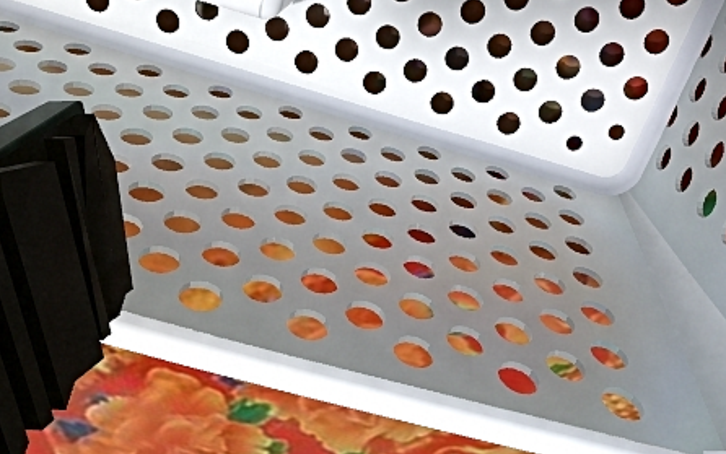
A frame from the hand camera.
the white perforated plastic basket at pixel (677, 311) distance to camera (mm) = 180
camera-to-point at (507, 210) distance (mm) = 203
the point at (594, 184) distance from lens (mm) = 229
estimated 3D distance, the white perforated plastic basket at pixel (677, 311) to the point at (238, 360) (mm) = 115
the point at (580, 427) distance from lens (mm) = 139
